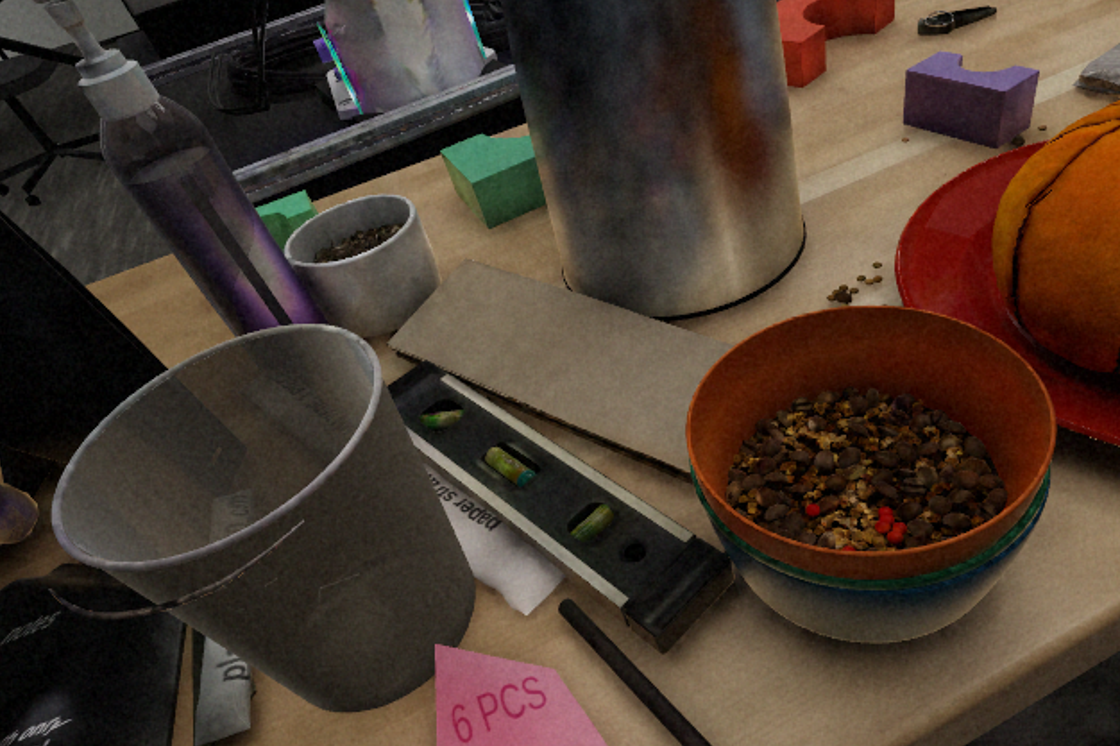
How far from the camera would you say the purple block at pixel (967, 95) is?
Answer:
Approximately 48.5 cm.
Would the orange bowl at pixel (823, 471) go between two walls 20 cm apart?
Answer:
Yes.
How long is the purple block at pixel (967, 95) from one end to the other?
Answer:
Approximately 8.3 cm.
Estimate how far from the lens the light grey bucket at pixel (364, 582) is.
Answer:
Approximately 23.5 cm.
